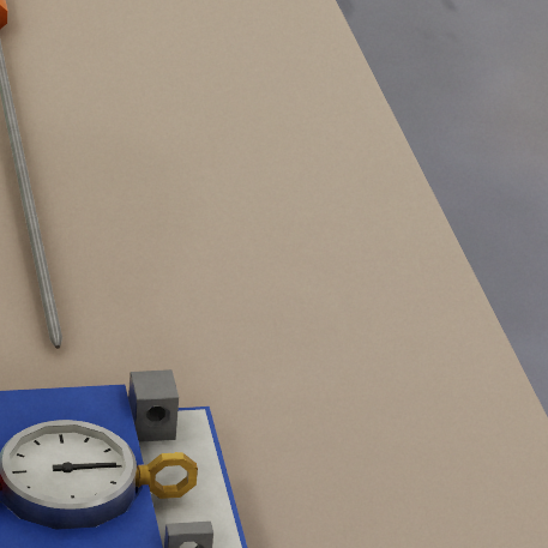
The range from the camera to the round dial at [77, 471] is 882 mm.
Measured in 3D, the distance from the surface at [313, 473] to the surface at [24, 157] is 223 mm.
Relative to the camera, the surface at [374, 470] sits at a depth of 972 mm.
From the lens, the surface at [497, 345] is about 1041 mm away.
